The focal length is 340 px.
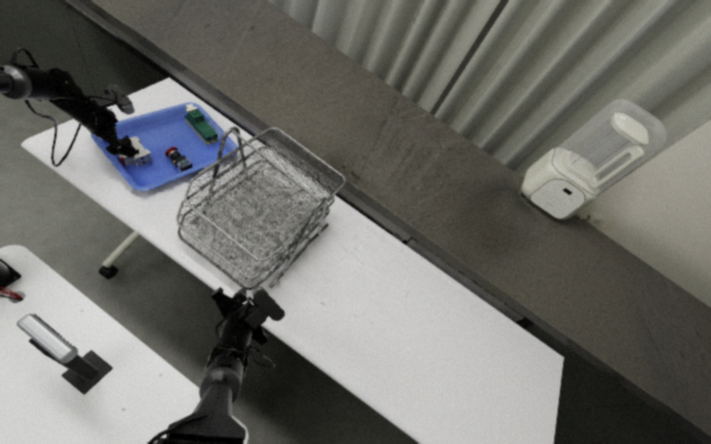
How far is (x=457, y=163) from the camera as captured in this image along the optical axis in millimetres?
1293

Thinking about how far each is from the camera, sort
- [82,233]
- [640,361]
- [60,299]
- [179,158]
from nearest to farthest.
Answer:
[60,299] → [179,158] → [640,361] → [82,233]

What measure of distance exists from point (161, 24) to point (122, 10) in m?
0.122

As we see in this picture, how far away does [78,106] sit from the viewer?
0.735 m

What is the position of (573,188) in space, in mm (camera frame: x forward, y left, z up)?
(1180, -755, 117)

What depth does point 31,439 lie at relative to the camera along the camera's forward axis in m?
0.603

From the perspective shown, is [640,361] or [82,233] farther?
[82,233]

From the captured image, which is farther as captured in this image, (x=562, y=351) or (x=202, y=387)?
(x=562, y=351)

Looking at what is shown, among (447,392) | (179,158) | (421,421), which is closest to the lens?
(421,421)

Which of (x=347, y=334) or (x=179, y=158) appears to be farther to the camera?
(x=179, y=158)

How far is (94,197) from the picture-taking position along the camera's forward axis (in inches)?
34.39

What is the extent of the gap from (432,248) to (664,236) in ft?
3.106

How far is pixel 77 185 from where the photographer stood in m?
0.877

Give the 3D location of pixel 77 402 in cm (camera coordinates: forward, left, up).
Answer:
(64.9, 52.9, -34.3)

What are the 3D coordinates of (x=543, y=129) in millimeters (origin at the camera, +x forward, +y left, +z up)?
(1268, -699, 344)

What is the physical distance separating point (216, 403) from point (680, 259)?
1.668 metres

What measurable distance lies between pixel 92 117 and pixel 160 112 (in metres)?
0.274

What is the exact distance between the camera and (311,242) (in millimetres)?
983

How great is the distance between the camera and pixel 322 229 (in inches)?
40.40

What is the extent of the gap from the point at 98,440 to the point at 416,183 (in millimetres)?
1012

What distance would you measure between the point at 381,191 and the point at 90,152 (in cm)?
82.4

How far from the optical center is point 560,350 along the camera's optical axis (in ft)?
3.590

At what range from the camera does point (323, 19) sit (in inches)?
55.77
